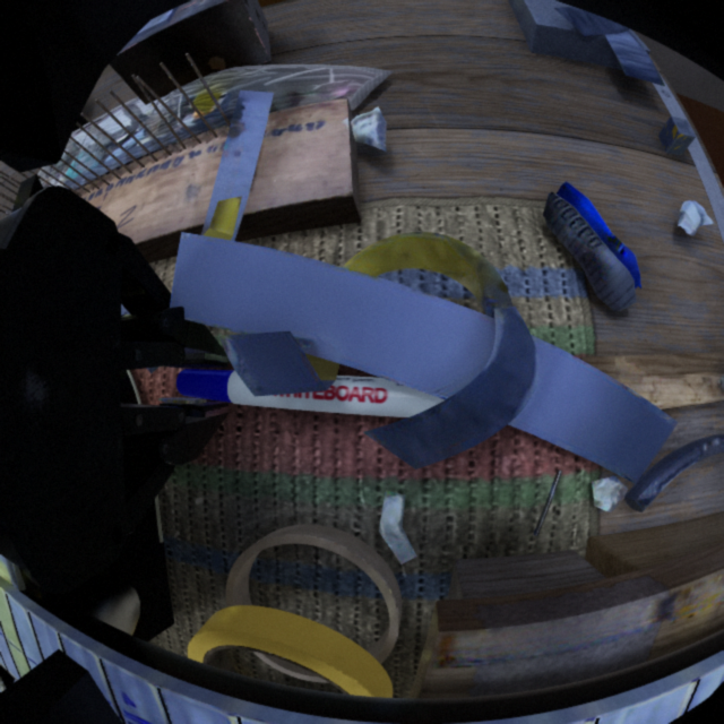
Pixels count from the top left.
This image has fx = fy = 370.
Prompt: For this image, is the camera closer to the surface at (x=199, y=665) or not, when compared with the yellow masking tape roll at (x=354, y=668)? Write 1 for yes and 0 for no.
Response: 1

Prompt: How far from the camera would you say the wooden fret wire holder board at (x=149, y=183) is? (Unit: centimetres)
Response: 17.3 cm

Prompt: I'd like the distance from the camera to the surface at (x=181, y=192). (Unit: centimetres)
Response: 16.6 cm

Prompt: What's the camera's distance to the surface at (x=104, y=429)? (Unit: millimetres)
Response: 70 mm

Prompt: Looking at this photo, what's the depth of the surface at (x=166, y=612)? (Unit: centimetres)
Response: 14.2 cm

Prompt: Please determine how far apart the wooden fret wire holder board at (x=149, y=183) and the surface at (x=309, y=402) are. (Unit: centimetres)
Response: 16.3 cm

